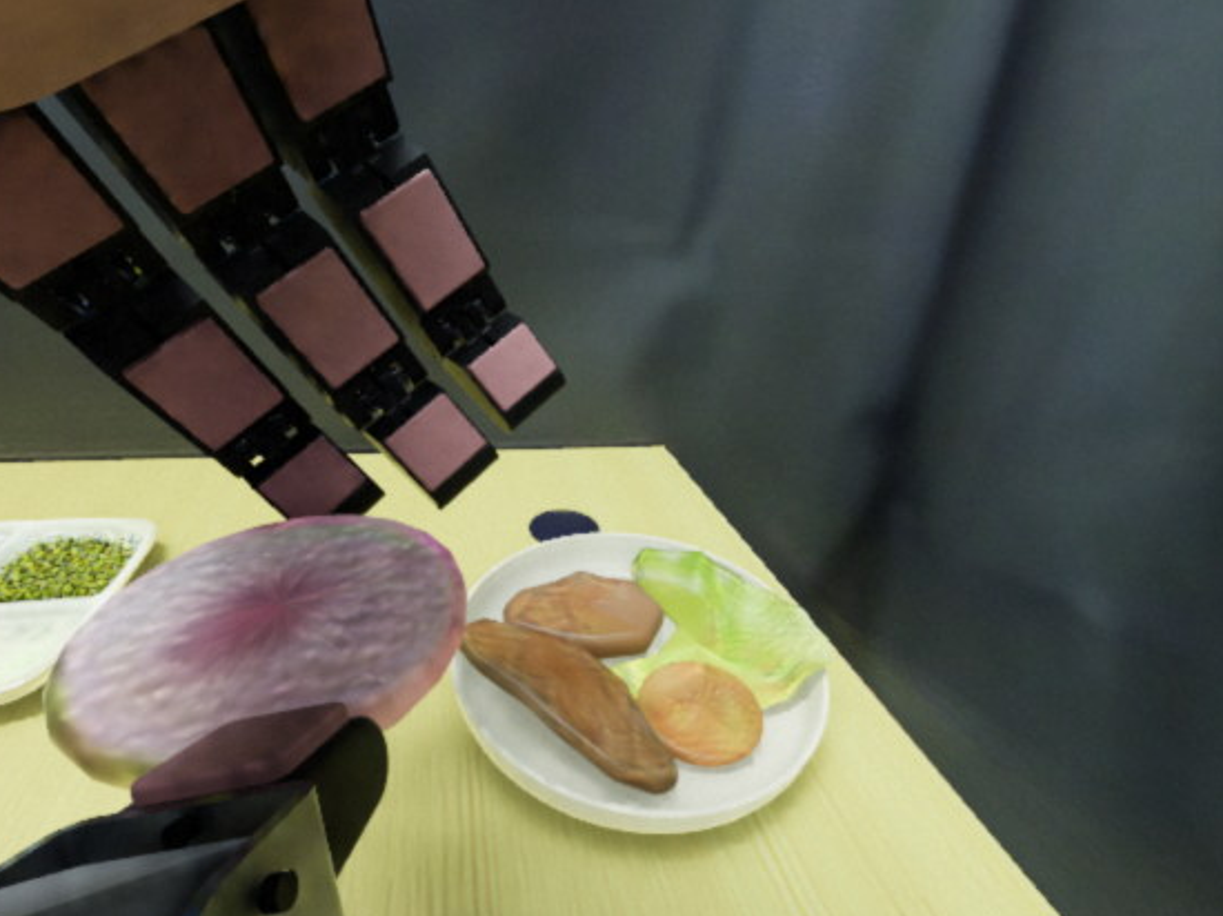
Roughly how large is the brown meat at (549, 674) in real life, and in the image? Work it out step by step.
Real size ≈ 13.0 cm
Edges: (480, 618), (678, 780)
Apparent size = sqrt((678 - 480)^2 + (780 - 618)^2) = 256 px
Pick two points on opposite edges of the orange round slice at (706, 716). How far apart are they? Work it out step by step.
Real size ≈ 6.7 cm
Edges: (670, 662), (737, 762)
Apparent size = sqrt((737 - 670)^2 + (762 - 662)^2) = 120 px
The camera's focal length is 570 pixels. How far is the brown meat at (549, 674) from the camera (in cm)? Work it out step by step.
Distance = focal length * real size / apparent size = 570 * 13.0 / 256 = 28.9 cm
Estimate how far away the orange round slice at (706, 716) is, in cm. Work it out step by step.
Distance = focal length * real size / apparent size = 570 * 6.7 / 120 = 31.8 cm
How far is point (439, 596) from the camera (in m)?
0.138
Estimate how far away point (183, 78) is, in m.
0.106
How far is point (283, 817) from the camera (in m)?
0.064
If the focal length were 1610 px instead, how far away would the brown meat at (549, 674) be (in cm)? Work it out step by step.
Distance = focal length * real size / apparent size = 1610 * 13.0 / 256 = 81.8 cm
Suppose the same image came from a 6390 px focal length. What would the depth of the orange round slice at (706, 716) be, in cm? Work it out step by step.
Distance = focal length * real size / apparent size = 6390 * 6.7 / 120 = 356.8 cm
